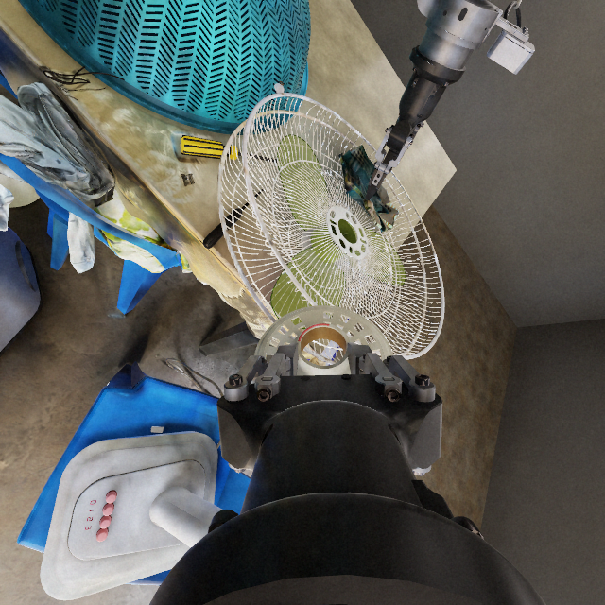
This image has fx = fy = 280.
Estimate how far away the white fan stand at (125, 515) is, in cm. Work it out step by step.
Actual span ≈ 28.0 cm
Edge pixels: (51, 523), (218, 506)
Span in the image = sqrt((218 - 51)^2 + (523 - 506)^2) = 168 px
Distance from the camera = focal length * actual span / span in the image = 280 * 28.0 / 168 = 46.7 cm
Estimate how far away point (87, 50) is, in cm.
35.9
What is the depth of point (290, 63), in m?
0.453
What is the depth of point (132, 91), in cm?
38.7
